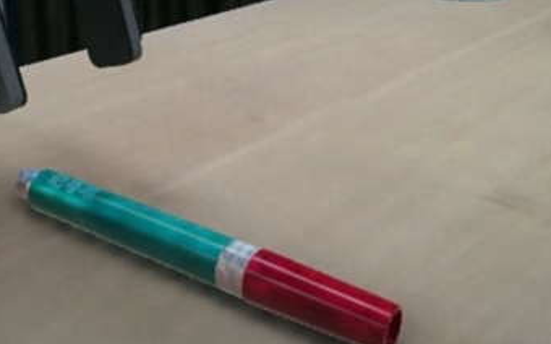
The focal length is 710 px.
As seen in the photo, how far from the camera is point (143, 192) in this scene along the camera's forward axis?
28.0 centimetres

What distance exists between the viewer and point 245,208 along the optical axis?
0.893 feet

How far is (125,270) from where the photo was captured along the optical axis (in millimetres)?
232

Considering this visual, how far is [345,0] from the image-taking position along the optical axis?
580 millimetres

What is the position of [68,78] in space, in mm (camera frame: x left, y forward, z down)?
(119, 396, -54)

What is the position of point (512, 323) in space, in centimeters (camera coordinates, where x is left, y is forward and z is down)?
(-6.7, 22.1, 4.3)

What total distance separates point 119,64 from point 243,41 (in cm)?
22.7

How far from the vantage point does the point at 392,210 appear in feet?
0.908

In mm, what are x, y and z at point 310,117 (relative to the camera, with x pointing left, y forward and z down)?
(-16, 355, -27)

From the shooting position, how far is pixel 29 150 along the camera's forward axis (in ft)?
1.015

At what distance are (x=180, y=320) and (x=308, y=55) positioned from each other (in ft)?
0.869

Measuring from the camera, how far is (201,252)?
0.220m

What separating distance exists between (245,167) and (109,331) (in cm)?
11.4

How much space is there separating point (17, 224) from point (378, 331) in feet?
0.444

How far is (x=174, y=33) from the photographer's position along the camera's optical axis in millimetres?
485

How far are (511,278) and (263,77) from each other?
20.4cm

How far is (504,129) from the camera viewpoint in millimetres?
351
